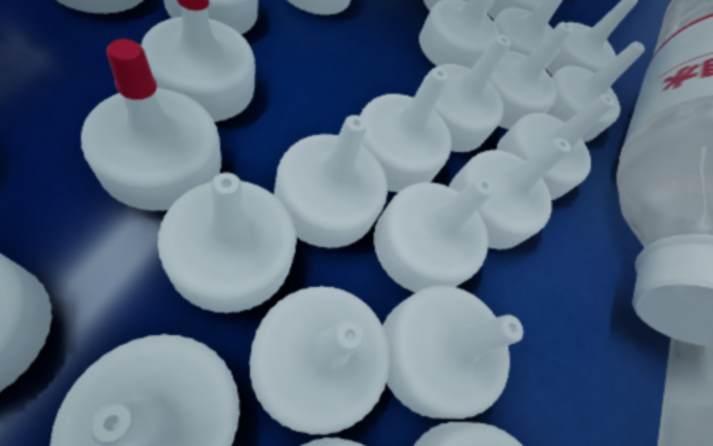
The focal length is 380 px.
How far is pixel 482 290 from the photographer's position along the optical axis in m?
0.12

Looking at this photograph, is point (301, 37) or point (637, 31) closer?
point (301, 37)

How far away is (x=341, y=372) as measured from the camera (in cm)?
8.3

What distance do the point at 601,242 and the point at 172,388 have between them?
15.1 cm

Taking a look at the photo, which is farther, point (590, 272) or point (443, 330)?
point (590, 272)

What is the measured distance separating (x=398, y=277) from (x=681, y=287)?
7.4 cm

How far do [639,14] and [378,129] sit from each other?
23.9cm

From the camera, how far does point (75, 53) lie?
0.397 feet

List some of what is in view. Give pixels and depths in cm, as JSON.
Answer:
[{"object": "red-tipped white cap", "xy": [129, 152], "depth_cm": 9.5}, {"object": "white spout cap", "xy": [236, 253], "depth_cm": 8.9}, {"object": "bare cap", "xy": [425, 239], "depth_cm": 10.6}]

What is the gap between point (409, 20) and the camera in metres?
0.17

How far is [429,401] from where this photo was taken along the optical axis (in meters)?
0.09

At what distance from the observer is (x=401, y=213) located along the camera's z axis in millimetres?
109

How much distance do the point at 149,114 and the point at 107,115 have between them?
0.02 meters

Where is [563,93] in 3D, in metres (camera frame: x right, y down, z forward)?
(0.087, -0.055, 0.158)

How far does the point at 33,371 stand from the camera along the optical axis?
83 millimetres

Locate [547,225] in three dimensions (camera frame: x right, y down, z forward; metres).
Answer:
(0.072, 0.001, 0.142)

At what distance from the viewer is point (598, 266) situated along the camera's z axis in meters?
0.14

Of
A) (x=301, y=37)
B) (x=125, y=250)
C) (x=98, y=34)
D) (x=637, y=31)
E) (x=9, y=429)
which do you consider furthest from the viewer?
(x=637, y=31)
